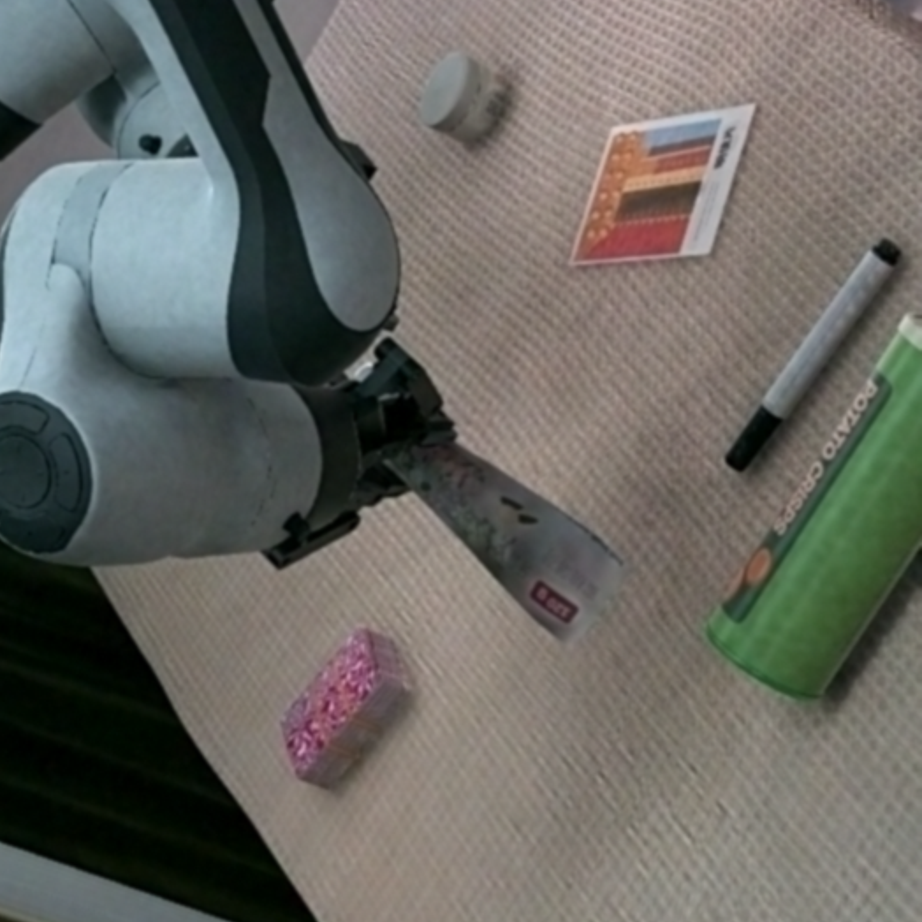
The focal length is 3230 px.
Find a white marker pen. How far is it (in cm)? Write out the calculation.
Pixel: (773, 402)
Endpoints: (770, 413), (893, 242)
Size in the image = √((893 − 770)² + (413 − 242)²) = 211 px
True size ≈ 10.9 cm
Distance from the camera = focal length × true size / size in the image = 3230 × 10.9 / 211 = 166.9 cm
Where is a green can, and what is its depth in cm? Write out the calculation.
Pixel: (819, 551)
Endpoints: (797, 484), (911, 560)
Size in the image = √((911 − 797)² + (560 − 484)²) = 137 px
True size ≈ 6.5 cm
Distance from the camera = focal length × true size / size in the image = 3230 × 6.5 / 137 = 153.2 cm
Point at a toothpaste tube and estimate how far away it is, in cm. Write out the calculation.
Pixel: (500, 505)
Endpoints: (475, 557), (534, 492)
Size in the image = √((534 − 475)² + (557 − 492)²) = 88 px
True size ≈ 4.5 cm
Distance from the camera = focal length × true size / size in the image = 3230 × 4.5 / 88 = 165.2 cm
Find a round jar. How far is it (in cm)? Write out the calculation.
Pixel: (493, 90)
Endpoints: (459, 142), (496, 70)
Size in the image = √((496 − 459)² + (142 − 70)²) = 81 px
True size ≈ 5.2 cm
Distance from the camera = focal length × true size / size in the image = 3230 × 5.2 / 81 = 207.4 cm
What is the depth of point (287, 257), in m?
1.341
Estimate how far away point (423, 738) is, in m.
1.905
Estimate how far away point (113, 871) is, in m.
2.452
